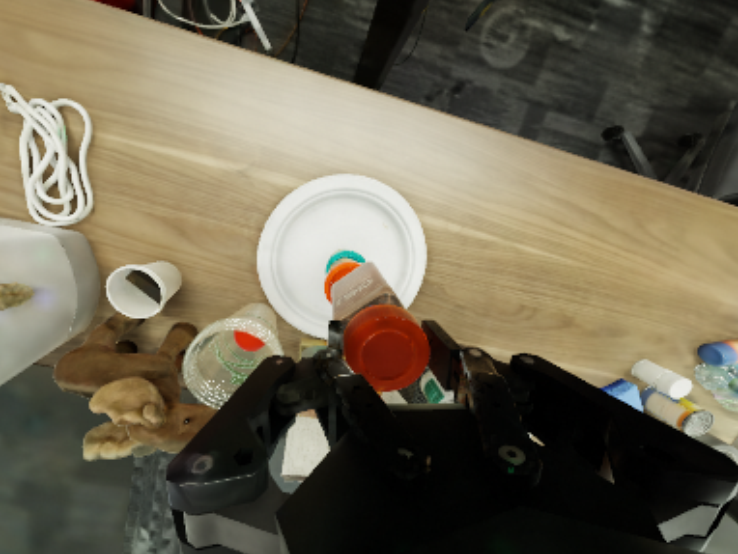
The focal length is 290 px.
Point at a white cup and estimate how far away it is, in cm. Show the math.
Position in the image: (136, 304)
Edge pixels: (141, 264), (147, 318)
Span in pixels = √((147 − 141)² + (318 − 264)²) = 54 px
Actual span ≈ 6.4 cm
Distance from the camera = focal length × actual span ÷ span in pixels = 290 × 6.4 ÷ 54 = 34.4 cm
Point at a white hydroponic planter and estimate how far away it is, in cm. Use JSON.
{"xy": [78, 290], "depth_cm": 34.5}
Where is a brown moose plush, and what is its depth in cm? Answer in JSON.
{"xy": [149, 387], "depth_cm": 27.4}
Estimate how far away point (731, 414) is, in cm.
51.3
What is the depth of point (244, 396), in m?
0.094
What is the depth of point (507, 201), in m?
0.386
